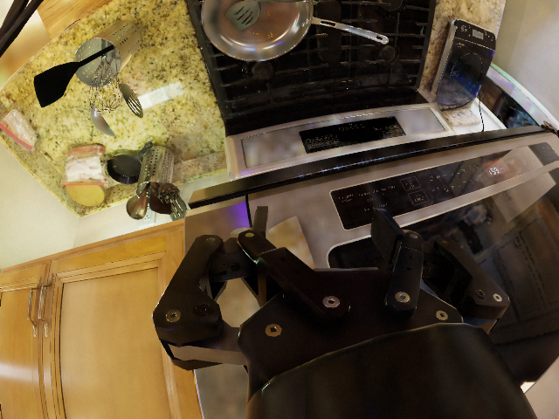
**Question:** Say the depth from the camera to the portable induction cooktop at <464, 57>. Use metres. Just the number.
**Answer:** 0.580

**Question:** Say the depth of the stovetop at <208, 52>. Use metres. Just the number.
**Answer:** 0.546

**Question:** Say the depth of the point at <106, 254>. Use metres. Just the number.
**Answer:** 0.327

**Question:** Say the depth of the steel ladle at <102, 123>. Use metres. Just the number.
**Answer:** 0.411

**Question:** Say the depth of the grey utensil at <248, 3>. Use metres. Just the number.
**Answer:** 0.405

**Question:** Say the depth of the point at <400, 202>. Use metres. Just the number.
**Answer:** 0.233

